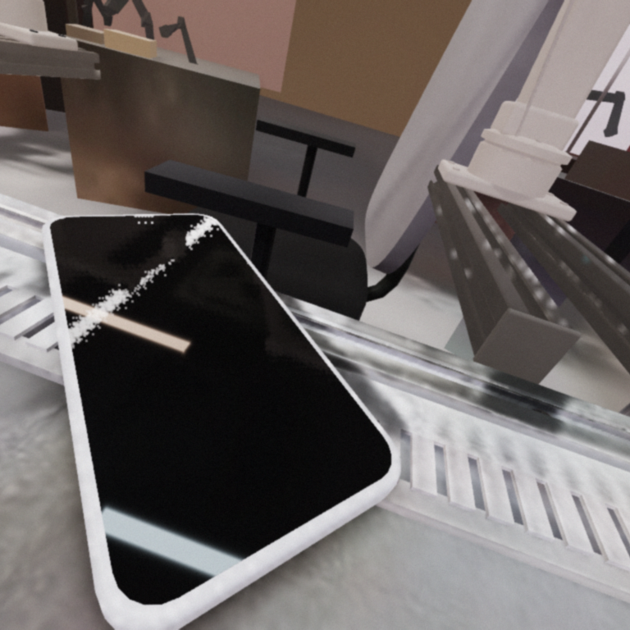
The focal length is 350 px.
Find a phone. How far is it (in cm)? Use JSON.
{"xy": [204, 483], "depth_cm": 7.8}
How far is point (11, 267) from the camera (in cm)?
13.3
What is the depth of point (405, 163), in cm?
69.4
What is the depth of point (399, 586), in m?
0.085
